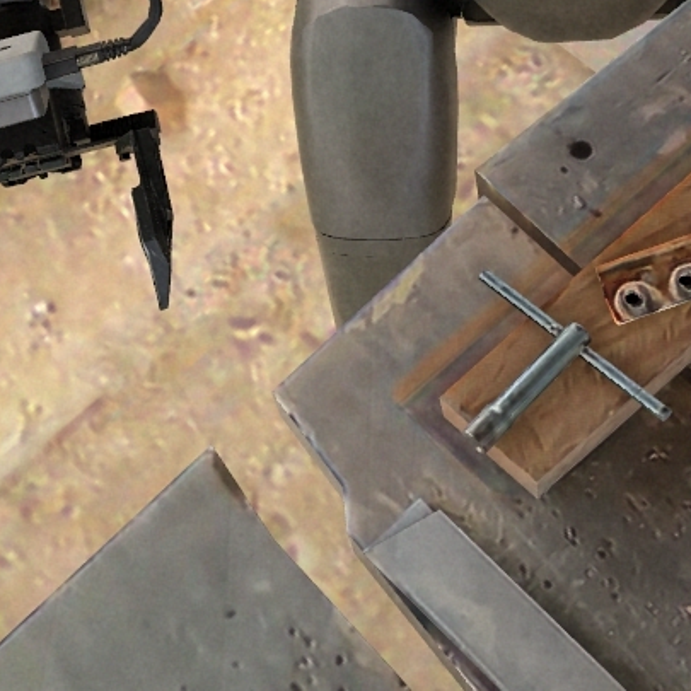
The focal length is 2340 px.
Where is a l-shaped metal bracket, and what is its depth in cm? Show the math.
Location: (427, 557)
Opposite edges: (464, 653), (523, 592)
Size in pixels = sqrt((523 - 464)**2 + (653 - 592)**2) = 85 px
Real size ~ 3.9 cm
Depth = focal length * real size / size in pixels = 2340 * 3.9 / 85 = 107.4 cm
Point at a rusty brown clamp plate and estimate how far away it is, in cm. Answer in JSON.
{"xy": [681, 268], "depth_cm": 108.1}
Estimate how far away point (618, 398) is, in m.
1.07
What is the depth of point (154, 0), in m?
0.96
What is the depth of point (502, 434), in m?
1.06
